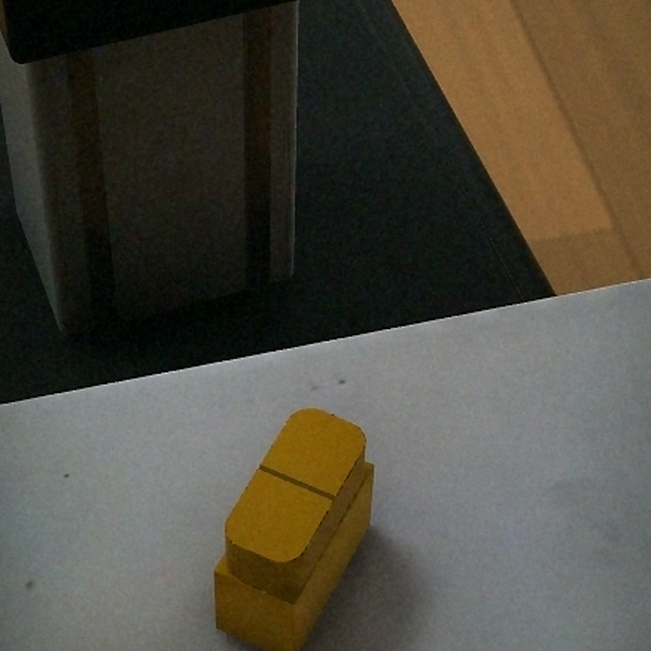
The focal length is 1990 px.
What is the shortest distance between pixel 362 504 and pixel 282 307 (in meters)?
0.714

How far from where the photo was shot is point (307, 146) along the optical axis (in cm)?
147.7

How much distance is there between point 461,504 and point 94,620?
0.135 metres

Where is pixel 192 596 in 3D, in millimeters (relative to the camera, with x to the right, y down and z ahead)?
(-45, 93, 679)

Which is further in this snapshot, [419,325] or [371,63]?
[371,63]

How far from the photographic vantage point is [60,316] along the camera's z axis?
4.424ft

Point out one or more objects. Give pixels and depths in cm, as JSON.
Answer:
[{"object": "yellow block", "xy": [289, 523], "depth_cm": 63.0}]

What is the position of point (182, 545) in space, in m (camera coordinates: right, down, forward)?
(-0.050, 0.077, 0.691)

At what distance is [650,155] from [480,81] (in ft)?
0.588

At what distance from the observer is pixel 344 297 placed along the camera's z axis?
1.389 m

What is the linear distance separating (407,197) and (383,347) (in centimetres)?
71.0

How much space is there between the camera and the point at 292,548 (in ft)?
2.048

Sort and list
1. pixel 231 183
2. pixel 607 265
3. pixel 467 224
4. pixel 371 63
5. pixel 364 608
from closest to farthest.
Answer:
pixel 364 608 → pixel 231 183 → pixel 467 224 → pixel 371 63 → pixel 607 265

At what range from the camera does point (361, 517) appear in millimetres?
679

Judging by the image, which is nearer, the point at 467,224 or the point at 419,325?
the point at 419,325

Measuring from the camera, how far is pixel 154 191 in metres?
1.279

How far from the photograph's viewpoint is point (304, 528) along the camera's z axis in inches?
24.76

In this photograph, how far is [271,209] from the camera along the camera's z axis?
1.334 meters
